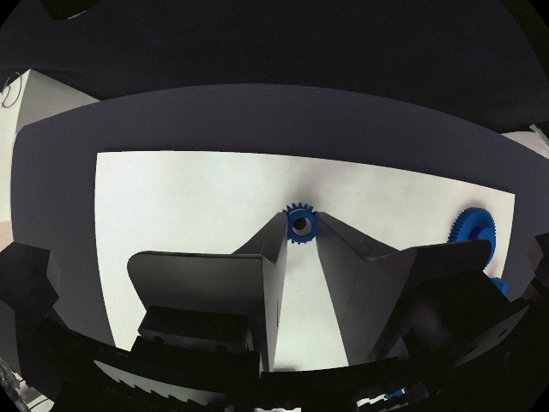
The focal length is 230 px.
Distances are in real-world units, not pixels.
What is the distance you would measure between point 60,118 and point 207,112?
16.7cm

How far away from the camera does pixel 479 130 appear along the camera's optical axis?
0.452ft

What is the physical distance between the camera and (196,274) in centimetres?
3.8

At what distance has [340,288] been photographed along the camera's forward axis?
0.076 meters

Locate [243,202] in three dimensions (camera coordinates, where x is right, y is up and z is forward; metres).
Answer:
(-0.019, 0.002, 0.137)

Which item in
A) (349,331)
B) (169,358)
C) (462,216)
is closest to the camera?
(169,358)

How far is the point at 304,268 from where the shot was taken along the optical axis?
0.140 meters

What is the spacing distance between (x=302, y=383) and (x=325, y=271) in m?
0.068

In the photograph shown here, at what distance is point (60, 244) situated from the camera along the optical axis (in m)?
0.147

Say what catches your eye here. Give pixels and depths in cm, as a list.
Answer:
- small blue gear (293,233): 10.6 cm

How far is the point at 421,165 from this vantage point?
0.141 m

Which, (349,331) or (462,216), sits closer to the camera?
(349,331)

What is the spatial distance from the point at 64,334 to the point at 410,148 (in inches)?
8.16

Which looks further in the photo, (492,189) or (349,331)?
(492,189)

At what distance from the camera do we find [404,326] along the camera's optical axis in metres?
0.042

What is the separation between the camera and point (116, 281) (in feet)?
0.465

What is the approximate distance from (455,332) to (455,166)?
0.171 m

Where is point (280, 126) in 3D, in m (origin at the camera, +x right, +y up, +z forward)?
(0.004, 0.051, 0.140)
